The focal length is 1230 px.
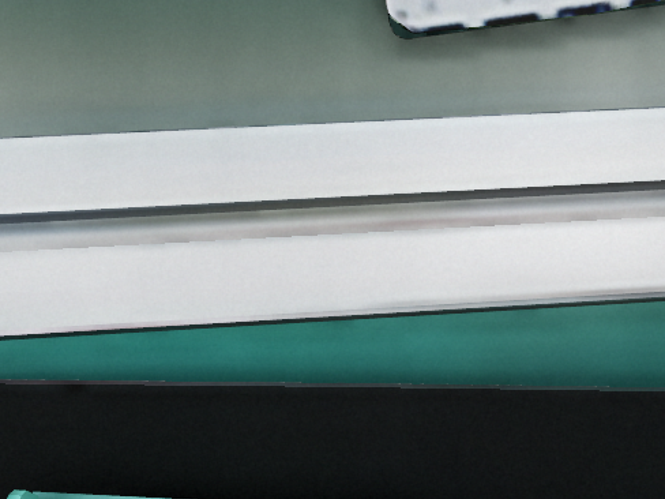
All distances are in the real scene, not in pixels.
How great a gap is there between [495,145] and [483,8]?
0.03 meters

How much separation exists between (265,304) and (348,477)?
0.04 m

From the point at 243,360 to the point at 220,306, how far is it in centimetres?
1.1

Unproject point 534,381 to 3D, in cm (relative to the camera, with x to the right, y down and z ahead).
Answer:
(3.8, 2.4, 22.7)

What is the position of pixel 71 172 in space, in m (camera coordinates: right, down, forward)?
(-0.049, -0.015, 0.236)

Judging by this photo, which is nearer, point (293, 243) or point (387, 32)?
point (293, 243)

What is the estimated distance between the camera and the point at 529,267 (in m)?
0.23

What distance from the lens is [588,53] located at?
0.825ft

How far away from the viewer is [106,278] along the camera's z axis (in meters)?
0.23

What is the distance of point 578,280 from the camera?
0.754ft

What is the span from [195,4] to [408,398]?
9.5 centimetres

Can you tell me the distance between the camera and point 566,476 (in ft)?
0.69

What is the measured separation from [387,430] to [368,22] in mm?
88

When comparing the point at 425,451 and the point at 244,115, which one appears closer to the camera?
the point at 425,451

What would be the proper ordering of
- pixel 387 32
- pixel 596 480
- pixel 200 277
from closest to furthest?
pixel 596 480 < pixel 200 277 < pixel 387 32

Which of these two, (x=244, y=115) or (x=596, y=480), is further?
(x=244, y=115)

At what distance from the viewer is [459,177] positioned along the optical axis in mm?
237

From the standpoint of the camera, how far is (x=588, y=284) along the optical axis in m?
0.23

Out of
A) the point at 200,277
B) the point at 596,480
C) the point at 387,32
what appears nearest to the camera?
the point at 596,480

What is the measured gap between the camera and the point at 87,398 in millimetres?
212

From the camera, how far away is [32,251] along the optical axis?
230 mm

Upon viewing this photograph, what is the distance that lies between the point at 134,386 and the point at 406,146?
0.229 ft

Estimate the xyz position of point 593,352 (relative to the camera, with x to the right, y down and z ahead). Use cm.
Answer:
(4.9, 1.9, 22.9)
